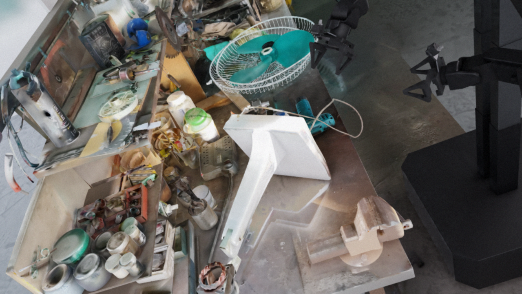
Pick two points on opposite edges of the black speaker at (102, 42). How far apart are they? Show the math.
Actual size ≈ 10.2 cm
Opposite edges: (89, 53), (114, 34)
Apparent size = sqrt((114 - 89)^2 + (53 - 34)^2) = 31 px
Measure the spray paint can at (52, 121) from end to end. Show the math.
Actual size ≈ 17.6 cm
Opposite edges: (25, 85), (69, 144)
Apparent size = sqrt((69 - 25)^2 + (144 - 85)^2) = 74 px
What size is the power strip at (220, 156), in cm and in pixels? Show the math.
Actual size ≈ 12.7 cm
Opposite edges: (199, 159), (236, 155)
Apparent size = sqrt((236 - 199)^2 + (159 - 155)^2) = 37 px
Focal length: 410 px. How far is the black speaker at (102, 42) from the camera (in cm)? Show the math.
Distance = focal length * actual size / apparent size = 410 * 10.2 / 31 = 134.9 cm
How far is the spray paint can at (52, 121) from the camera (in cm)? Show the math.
Distance = focal length * actual size / apparent size = 410 * 17.6 / 74 = 97.5 cm
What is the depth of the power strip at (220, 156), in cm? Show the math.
Distance = focal length * actual size / apparent size = 410 * 12.7 / 37 = 140.7 cm
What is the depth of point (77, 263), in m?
0.870
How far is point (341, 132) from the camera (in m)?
1.225
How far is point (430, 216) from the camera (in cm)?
165.2
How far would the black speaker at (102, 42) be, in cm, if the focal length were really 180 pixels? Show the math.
Distance = focal length * actual size / apparent size = 180 * 10.2 / 31 = 59.2 cm
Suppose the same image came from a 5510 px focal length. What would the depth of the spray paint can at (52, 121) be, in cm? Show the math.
Distance = focal length * actual size / apparent size = 5510 * 17.6 / 74 = 1310.5 cm
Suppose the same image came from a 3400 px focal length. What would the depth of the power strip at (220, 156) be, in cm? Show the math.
Distance = focal length * actual size / apparent size = 3400 * 12.7 / 37 = 1167.0 cm
